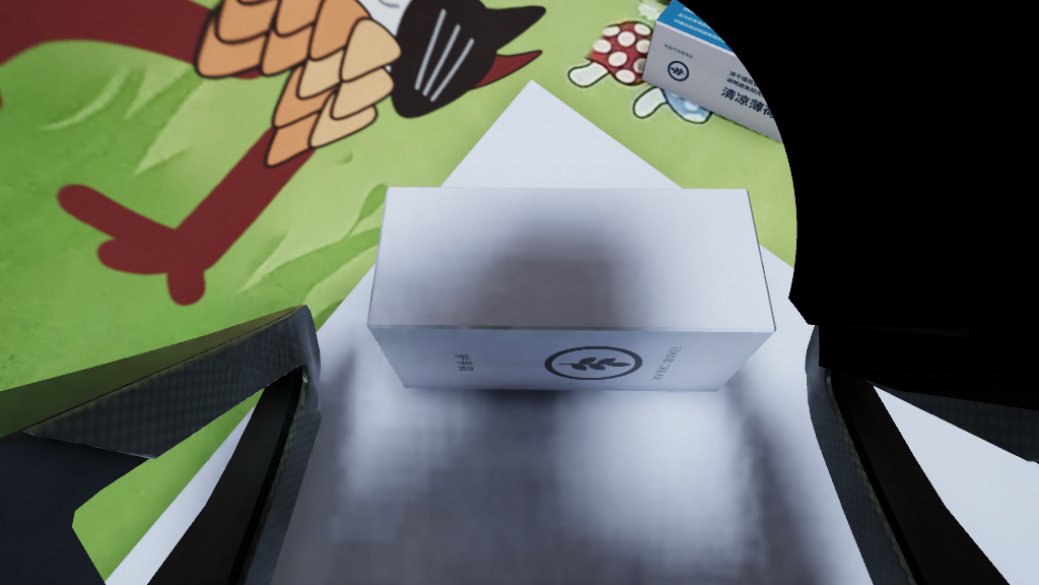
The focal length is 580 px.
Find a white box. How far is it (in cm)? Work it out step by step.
Pixel: (681, 253)
Edge pixels: (372, 287), (768, 290)
Apparent span = sqrt((768 - 372)^2 + (290 - 287)^2) = 396 px
Actual span: about 8.1 cm
Depth = focal length * actual span / apparent span = 580 * 8.1 / 396 = 11.9 cm
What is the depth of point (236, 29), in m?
0.186
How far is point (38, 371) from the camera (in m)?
0.158
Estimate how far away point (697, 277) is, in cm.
11.9
